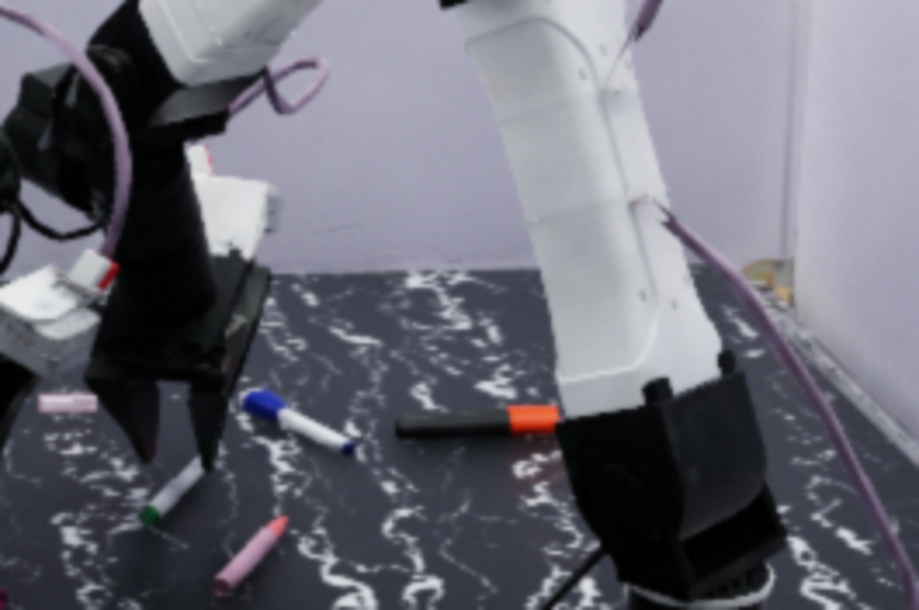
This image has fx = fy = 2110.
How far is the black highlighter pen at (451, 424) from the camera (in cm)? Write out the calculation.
Actual size: about 7.6 cm
Endpoints: (395, 428), (512, 420)
Size in pixels = sqrt((512 - 395)^2 + (428 - 420)^2) = 117 px
Depth = focal length * actual size / size in pixels = 2110 * 7.6 / 117 = 137.1 cm
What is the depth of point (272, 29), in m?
1.062
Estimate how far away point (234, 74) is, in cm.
110.2
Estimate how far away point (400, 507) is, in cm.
126.0
